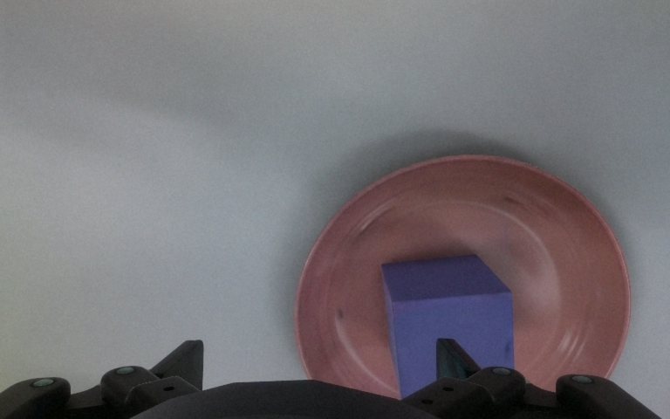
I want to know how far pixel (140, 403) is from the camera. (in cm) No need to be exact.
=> 10 cm
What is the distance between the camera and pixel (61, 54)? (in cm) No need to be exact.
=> 27 cm
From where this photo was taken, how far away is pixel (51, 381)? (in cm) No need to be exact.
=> 12 cm
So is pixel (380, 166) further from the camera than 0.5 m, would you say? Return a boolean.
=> false
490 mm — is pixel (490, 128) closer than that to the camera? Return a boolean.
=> true
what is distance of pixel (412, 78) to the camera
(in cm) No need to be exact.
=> 27 cm
